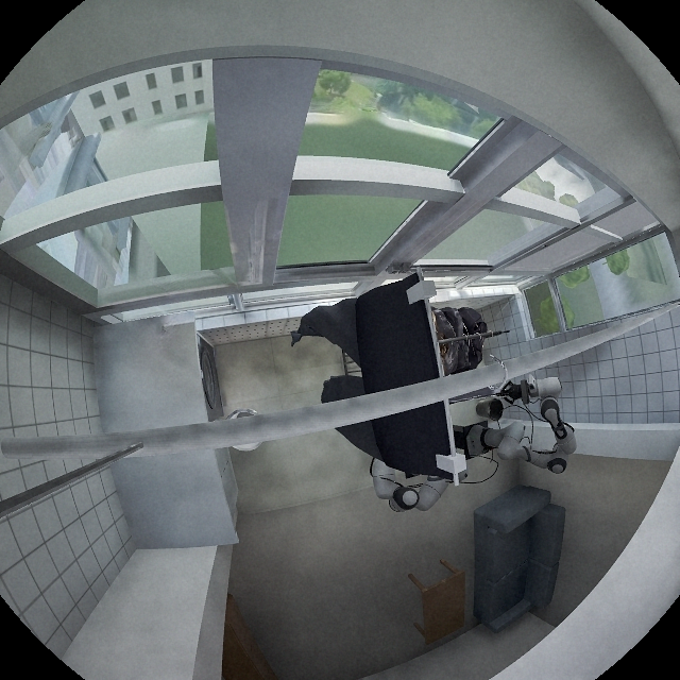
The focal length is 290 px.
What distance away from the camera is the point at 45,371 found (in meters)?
0.813

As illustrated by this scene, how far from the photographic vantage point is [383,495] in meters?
1.187

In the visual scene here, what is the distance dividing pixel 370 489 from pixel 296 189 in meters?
2.727

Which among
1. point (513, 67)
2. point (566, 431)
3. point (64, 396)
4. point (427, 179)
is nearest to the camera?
point (513, 67)

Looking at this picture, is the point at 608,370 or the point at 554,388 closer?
the point at 554,388

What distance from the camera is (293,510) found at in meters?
2.423

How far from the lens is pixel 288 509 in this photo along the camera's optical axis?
94.98 inches

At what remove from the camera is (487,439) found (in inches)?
62.90

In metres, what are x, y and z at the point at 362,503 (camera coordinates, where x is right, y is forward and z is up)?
(0.228, 2.604, -1.625)

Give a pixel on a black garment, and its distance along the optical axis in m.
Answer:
(396, 330), 0.518 m

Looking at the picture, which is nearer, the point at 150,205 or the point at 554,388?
the point at 150,205

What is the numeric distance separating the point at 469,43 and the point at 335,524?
10.522ft

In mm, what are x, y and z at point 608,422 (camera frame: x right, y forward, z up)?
(2276, 1673, -699)

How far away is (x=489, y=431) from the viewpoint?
1.614 metres

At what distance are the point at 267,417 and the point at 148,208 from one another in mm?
756

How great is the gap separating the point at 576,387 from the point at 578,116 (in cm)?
248.4

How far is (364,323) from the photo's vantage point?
64.5cm

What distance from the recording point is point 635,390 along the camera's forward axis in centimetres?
142.1
